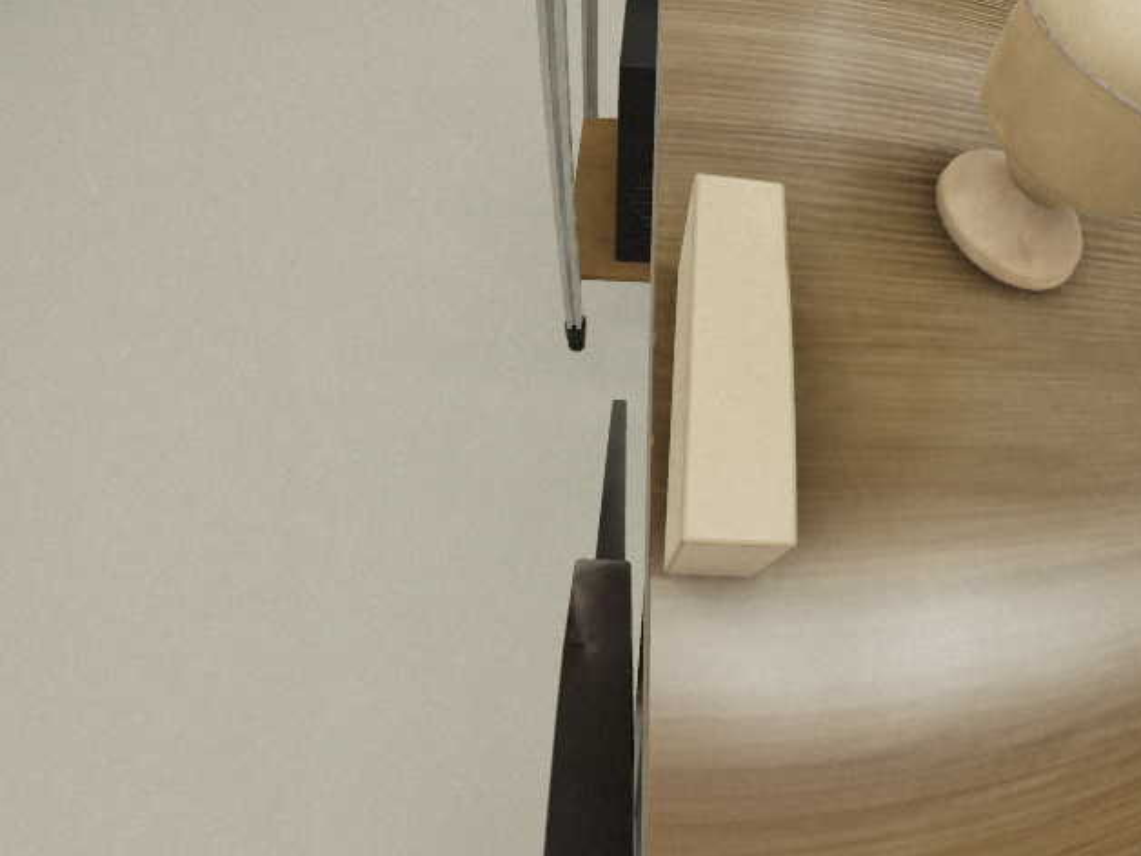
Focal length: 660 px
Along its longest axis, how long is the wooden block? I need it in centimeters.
Roughly 6.3 cm.
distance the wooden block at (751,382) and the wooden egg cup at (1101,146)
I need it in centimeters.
Roughly 7.6 cm.
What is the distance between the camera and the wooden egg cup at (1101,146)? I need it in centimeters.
Roughly 9.5 cm.
